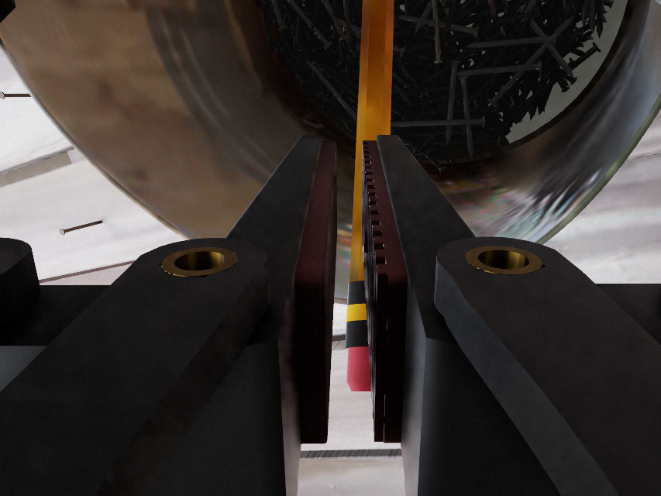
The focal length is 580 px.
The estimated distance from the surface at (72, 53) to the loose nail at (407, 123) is 0.125 meters.
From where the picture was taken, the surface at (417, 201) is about 0.078 meters away.
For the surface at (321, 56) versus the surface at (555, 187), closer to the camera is the surface at (555, 187).
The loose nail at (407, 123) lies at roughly 0.235 meters from the camera.
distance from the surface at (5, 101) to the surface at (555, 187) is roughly 0.352 meters
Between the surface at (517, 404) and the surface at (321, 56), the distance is 0.234 meters.
